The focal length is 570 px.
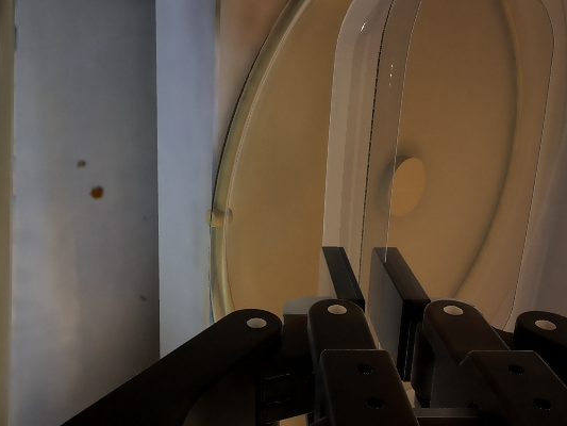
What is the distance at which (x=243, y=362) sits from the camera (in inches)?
4.07

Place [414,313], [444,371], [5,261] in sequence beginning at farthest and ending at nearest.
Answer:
1. [5,261]
2. [414,313]
3. [444,371]

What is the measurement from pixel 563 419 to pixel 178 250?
16.2 cm

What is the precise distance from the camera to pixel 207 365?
0.330ft

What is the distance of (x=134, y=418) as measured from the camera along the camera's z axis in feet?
0.28

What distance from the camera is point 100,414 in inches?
3.42

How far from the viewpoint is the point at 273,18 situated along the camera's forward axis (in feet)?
0.64

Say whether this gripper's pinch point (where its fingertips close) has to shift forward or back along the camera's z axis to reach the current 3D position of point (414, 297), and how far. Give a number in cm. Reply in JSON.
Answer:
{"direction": "back", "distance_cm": 3.6}

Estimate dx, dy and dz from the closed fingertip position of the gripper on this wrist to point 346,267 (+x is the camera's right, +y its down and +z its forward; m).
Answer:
(-0.005, -0.005, -0.021)

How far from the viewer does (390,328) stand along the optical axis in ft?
0.47

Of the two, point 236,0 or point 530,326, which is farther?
point 236,0

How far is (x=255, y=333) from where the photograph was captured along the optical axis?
0.11 m

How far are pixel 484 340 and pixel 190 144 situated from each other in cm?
12.5

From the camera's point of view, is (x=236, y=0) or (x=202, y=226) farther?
(x=202, y=226)

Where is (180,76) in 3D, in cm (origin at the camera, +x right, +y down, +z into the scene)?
(-3.6, -4.8, 19.9)

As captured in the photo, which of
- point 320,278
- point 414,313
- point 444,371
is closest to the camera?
point 444,371

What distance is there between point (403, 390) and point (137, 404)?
0.04 meters

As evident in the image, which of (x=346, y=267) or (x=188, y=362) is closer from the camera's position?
(x=188, y=362)

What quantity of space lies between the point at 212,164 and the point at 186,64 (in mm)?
35

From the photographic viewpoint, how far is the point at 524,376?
0.303ft

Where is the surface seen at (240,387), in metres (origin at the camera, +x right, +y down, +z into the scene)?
(-0.008, 0.032, 0.104)

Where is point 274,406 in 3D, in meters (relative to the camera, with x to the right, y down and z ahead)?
(-0.002, 0.039, 0.117)

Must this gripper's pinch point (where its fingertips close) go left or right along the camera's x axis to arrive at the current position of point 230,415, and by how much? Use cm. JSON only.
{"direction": "left", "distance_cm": 3.1}

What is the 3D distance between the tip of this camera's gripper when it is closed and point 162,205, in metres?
0.09

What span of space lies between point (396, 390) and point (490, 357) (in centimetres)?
2.0

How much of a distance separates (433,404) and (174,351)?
0.176 feet

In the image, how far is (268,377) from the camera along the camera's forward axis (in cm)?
11.3
